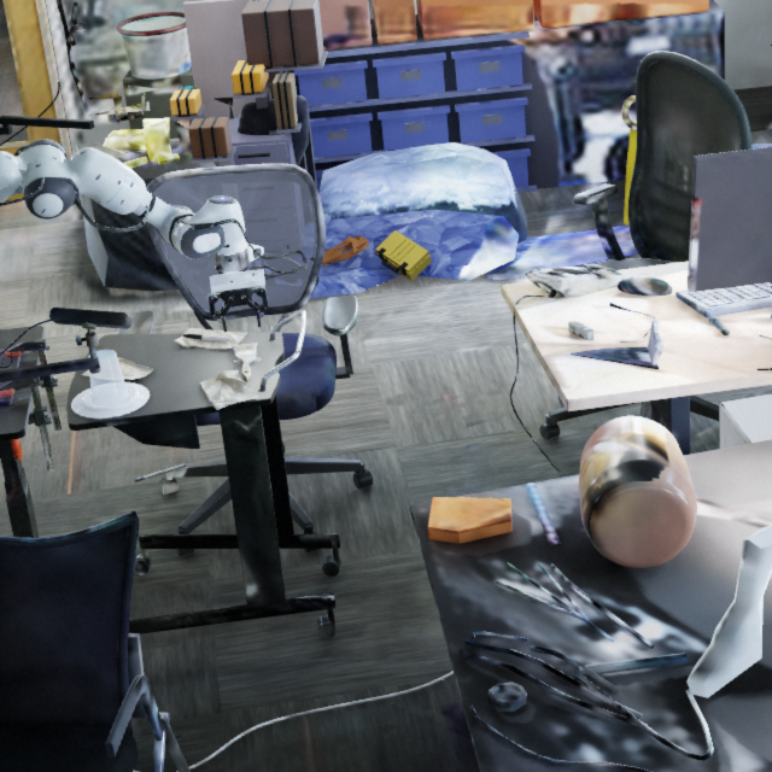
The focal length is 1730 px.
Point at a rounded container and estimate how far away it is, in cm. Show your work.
Pixel: (649, 516)
Edge pixels: (580, 506), (691, 478)
Size in the image = √((691 − 580)² + (506 − 478)²) = 114 px
Actual size ≈ 23.4 cm
Depth = focal length × actual size ÷ size in the image = 1730 × 23.4 ÷ 114 = 355.1 cm
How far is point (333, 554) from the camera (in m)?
4.723
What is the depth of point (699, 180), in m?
4.029
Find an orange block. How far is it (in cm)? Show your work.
Pixel: (456, 525)
Edge pixels: (429, 520), (511, 520)
Size in the image = 511 − 429 = 82 px
Actual size ≈ 17.8 cm
Depth = focal length × actual size ÷ size in the image = 1730 × 17.8 ÷ 82 = 375.5 cm
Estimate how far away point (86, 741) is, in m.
3.398
